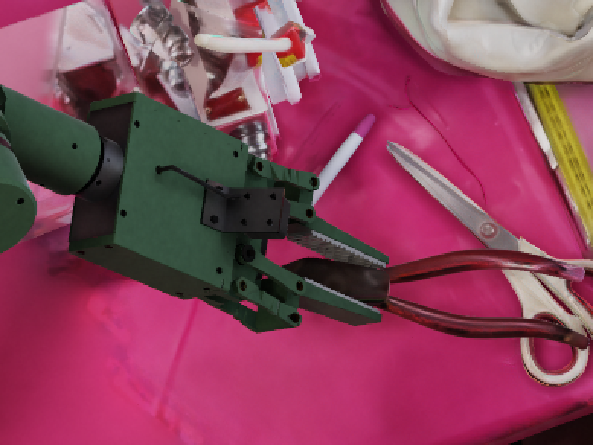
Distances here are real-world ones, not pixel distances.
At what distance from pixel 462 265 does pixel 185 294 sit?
0.190m

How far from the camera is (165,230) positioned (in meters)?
1.811

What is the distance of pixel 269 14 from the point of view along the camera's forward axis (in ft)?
6.479

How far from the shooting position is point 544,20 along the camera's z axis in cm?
199.9

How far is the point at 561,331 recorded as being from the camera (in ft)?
6.326

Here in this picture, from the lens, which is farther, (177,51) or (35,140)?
(177,51)

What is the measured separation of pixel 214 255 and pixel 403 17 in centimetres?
27.8

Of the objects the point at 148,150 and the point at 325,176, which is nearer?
the point at 148,150

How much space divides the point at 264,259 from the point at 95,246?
0.408 ft

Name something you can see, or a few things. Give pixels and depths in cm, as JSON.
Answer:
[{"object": "white handled scissors", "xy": [484, 232], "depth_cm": 201.2}, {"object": "red handled pliers", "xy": [368, 290], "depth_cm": 194.6}]

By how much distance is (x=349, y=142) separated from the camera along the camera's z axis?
2.037 meters

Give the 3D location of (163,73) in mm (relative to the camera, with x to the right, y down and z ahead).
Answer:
(-82, -92, 1972)

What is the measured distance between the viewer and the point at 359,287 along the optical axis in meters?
1.947

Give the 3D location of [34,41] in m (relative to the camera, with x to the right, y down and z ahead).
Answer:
(-0.167, -0.115, 2.020)

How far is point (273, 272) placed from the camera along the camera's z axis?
187.6 centimetres

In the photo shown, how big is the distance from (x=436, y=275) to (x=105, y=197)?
0.820 feet

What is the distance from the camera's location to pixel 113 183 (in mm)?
1793
